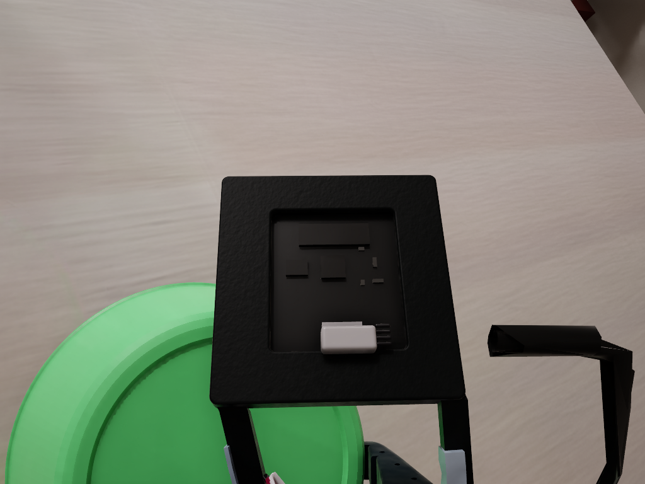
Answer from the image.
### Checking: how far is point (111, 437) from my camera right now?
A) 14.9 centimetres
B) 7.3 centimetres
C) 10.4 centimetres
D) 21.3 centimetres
A

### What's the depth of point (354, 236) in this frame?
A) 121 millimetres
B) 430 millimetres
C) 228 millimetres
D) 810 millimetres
A

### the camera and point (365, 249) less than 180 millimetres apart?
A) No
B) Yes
B

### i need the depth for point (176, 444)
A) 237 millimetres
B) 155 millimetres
B

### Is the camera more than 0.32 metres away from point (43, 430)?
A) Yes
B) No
B

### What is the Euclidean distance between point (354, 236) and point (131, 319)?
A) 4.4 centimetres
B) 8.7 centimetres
B

